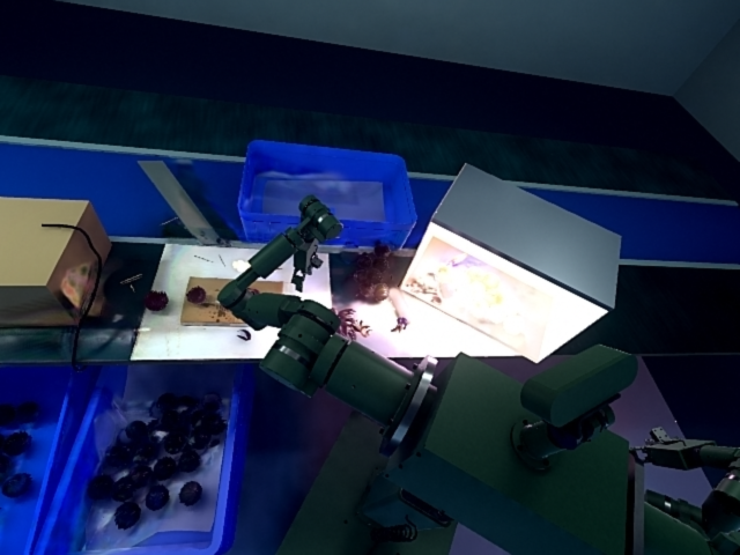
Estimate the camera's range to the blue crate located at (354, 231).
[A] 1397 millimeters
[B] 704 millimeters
A
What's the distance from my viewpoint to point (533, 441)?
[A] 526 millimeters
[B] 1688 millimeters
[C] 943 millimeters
A
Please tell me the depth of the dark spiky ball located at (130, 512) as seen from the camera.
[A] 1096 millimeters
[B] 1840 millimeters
A
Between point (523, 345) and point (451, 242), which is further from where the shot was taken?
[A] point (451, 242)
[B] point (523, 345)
A
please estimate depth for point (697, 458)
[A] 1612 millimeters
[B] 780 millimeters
B
